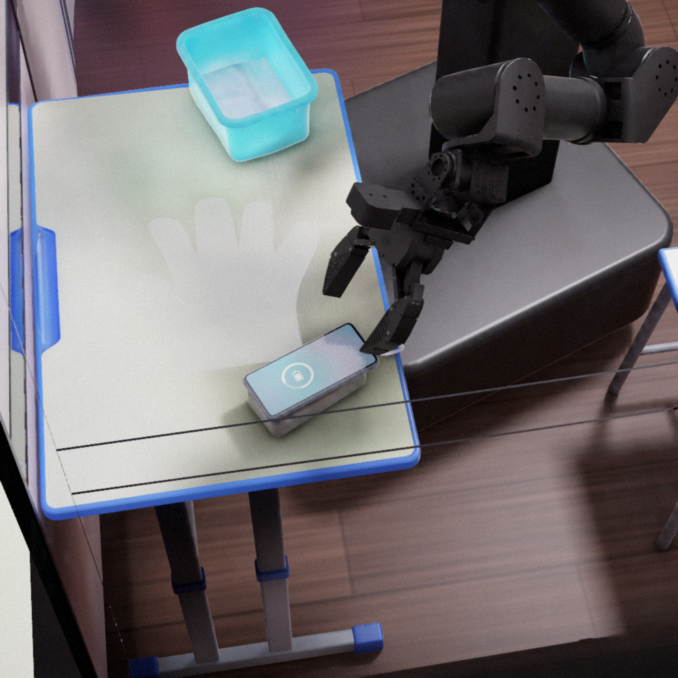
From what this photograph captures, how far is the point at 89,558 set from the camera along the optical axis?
2.14m

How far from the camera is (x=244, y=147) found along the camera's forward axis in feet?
6.09

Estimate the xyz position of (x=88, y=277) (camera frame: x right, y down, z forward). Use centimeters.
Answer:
(-33.3, -8.2, 178.4)

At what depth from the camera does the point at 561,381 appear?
253.0 centimetres

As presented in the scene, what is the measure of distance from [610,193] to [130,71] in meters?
1.16

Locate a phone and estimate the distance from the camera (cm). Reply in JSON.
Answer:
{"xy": [290, 385], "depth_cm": 163.6}

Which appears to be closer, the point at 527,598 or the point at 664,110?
the point at 664,110

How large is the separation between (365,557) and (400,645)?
0.554 ft

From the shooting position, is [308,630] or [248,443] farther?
[308,630]

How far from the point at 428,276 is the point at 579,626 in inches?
25.36

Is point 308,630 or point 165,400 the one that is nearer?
point 165,400

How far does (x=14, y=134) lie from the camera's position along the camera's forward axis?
177.3cm

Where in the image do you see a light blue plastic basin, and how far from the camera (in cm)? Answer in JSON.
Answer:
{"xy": [228, 38], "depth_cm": 192.1}

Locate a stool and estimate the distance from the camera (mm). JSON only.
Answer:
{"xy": [669, 261], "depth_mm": 2146}

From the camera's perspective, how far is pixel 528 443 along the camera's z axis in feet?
8.07

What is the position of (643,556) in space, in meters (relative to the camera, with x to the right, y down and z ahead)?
(0.531, 0.379, 2.338)

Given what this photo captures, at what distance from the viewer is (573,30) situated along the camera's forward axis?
161.7cm

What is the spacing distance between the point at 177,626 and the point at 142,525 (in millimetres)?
201

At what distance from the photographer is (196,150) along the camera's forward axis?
1.90 meters

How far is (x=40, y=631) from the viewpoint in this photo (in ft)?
7.43
